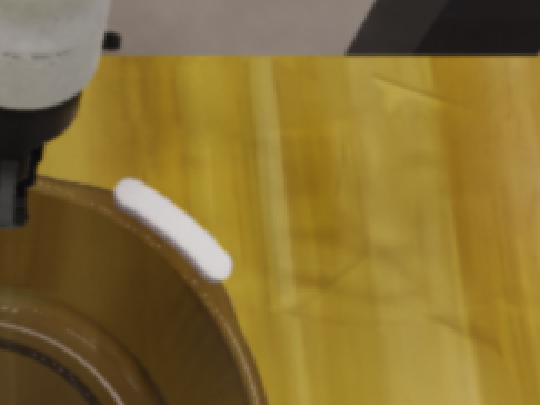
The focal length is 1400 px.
**Question:** Camera-to-spot at pixel [72, 90] range?
a: 1534 mm b: 749 mm
**Answer:** b

**Question:** Range to the spot at pixel [447, 5]?
a: 1482 mm b: 685 mm
**Answer:** a

**Question:** How far do you reckon the spot at pixel [21, 52] is from the spot at pixel [474, 27]?
a: 191 mm b: 415 mm c: 1964 mm d: 903 mm
**Answer:** d

**Question:** Compute the depth of the spot at pixel [474, 27] in camera coordinates.
a: 945 mm b: 1529 mm c: 584 mm
**Answer:** b

**Question:** Range to the spot at pixel [76, 94]?
a: 778 mm b: 187 mm c: 91 mm d: 381 mm
**Answer:** a

**Question:** Give an estimate of the distance between the spot at pixel [65, 67] and the spot at pixel [447, 5].
a: 1661 mm b: 407 mm c: 822 mm d: 201 mm
**Answer:** c

**Question:** Please report the distance between the lens and the spot at pixel [21, 52].
a: 703 mm b: 342 mm
**Answer:** a

